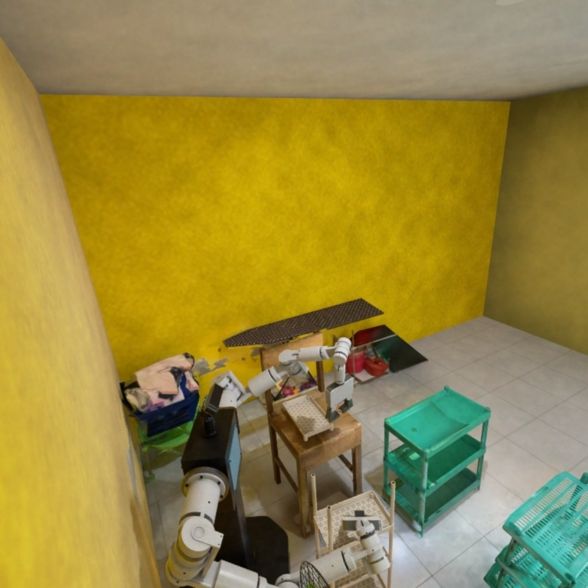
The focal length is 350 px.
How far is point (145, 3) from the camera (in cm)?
104.8
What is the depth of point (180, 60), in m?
1.61
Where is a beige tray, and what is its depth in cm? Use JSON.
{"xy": [305, 411], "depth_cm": 217.9}
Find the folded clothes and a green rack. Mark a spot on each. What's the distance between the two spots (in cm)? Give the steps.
Folded clothes: at (149, 393), depth ≈ 229.2 cm
Green rack: at (432, 474), depth ≈ 210.6 cm
Difference in the image plane ≈ 183.1 cm
Depth difference = 229.2 − 210.6 = 18.6 cm
Total distance = √(difference in the image plane² + depth difference²) = √(183.1² + 18.6²) = 184.0 cm
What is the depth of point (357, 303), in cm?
348.5
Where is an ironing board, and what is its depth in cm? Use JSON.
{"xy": [263, 337], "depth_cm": 294.1}
